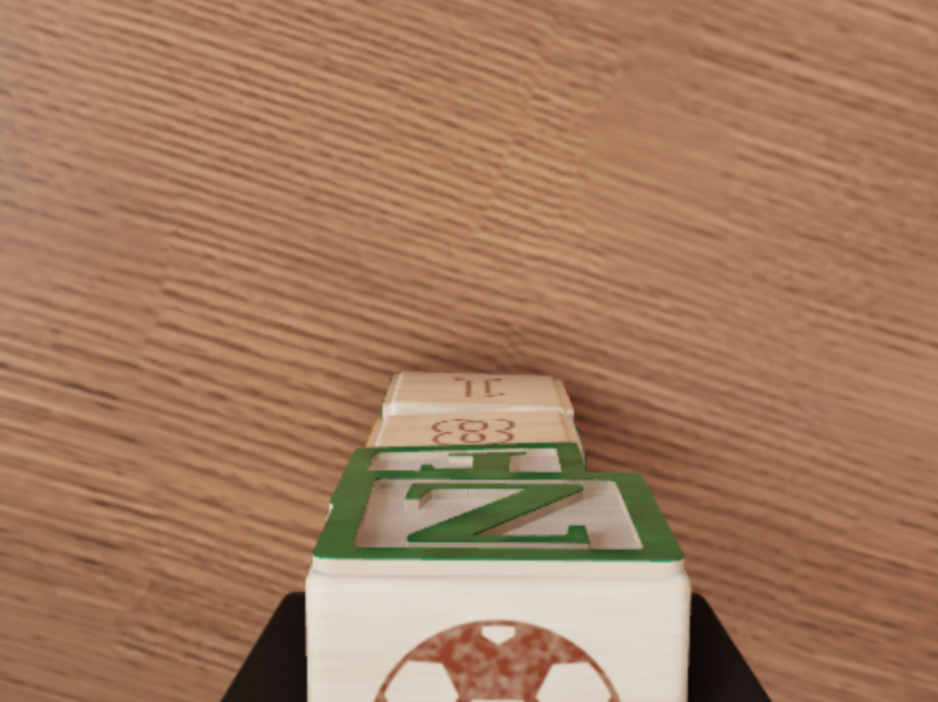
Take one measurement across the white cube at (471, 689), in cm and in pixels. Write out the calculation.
Real size: about 2.9 cm
Opposite edges: (307, 689), (687, 689)
Size in pixels = 687 - 307 = 380 px
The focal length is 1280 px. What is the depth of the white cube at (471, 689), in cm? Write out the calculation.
Depth = focal length * real size / size in pixels = 1280 * 2.9 / 380 = 9.8 cm
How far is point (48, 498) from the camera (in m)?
0.23
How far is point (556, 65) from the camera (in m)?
0.22
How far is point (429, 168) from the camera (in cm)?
21.8
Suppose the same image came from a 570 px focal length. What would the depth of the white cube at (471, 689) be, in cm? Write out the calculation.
Depth = focal length * real size / size in pixels = 570 * 2.9 / 380 = 4.3 cm
